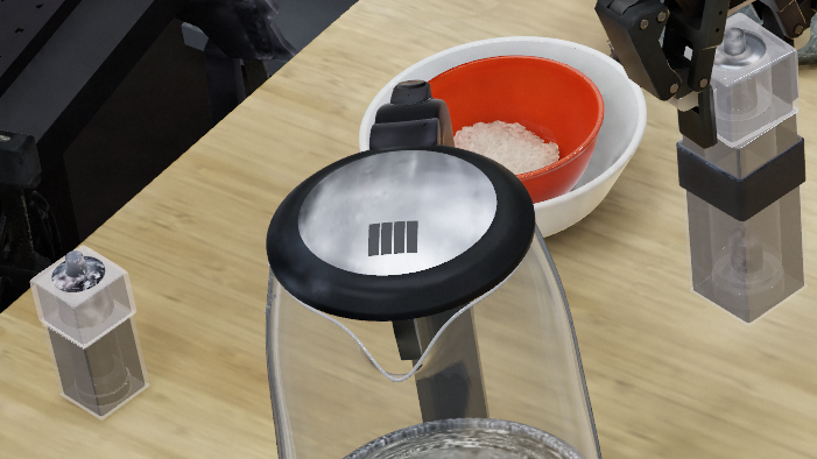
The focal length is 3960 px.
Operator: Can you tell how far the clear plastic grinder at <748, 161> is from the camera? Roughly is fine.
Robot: About 6 feet.
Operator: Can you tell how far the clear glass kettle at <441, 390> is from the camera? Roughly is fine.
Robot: About 6 feet.
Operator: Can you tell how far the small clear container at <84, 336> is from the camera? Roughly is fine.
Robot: About 7 feet.
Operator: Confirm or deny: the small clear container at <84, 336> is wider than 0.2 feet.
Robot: No.
